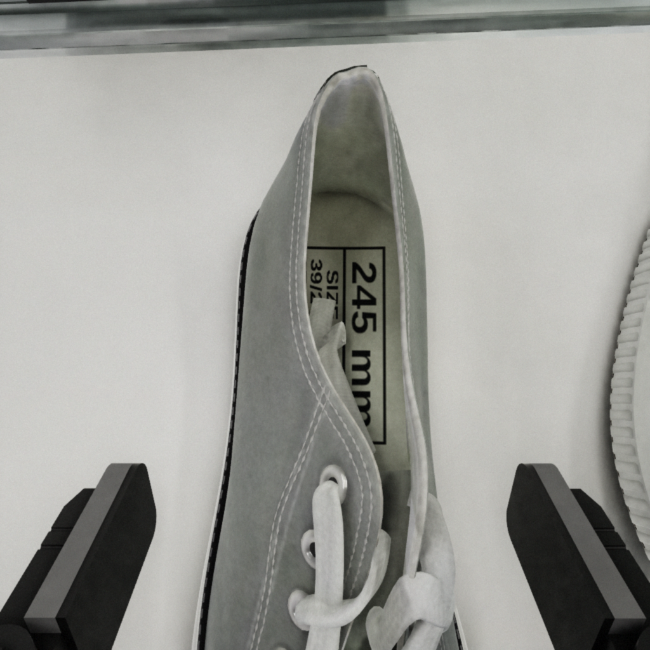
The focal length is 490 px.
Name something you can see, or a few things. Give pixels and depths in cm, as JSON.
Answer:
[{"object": "grey shoe", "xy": [377, 544], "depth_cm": 10.0}]

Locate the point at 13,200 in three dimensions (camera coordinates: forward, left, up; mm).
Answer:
(197, 126, 50)

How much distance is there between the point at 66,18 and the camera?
0.756 ft

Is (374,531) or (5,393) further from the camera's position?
(5,393)

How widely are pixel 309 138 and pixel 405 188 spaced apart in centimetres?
2.8

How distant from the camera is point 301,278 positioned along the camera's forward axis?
0.122m

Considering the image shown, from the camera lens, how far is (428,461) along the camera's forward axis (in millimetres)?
131

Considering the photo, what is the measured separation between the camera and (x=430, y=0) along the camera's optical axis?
9.13 inches

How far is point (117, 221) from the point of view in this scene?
195mm

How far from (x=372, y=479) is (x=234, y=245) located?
12.1cm

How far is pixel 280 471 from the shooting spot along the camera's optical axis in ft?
0.409

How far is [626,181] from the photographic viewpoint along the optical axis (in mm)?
198

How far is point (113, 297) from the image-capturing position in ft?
0.623

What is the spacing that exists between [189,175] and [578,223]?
158 millimetres

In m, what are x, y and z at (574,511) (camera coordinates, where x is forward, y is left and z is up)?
(0.096, -0.049, -0.037)

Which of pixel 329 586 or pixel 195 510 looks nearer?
pixel 329 586

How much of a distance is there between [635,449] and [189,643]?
167 millimetres

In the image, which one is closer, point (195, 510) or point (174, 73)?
point (195, 510)
